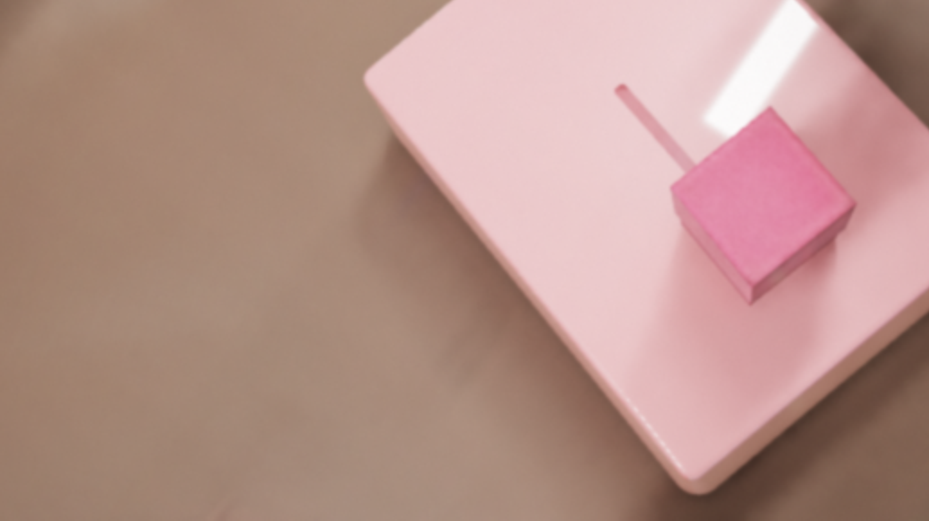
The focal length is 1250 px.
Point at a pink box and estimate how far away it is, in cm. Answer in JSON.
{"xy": [601, 81], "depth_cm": 71.7}
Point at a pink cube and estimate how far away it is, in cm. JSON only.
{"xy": [800, 209], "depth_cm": 56.3}
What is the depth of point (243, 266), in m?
0.842
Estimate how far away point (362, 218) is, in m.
0.835
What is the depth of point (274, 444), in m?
0.812
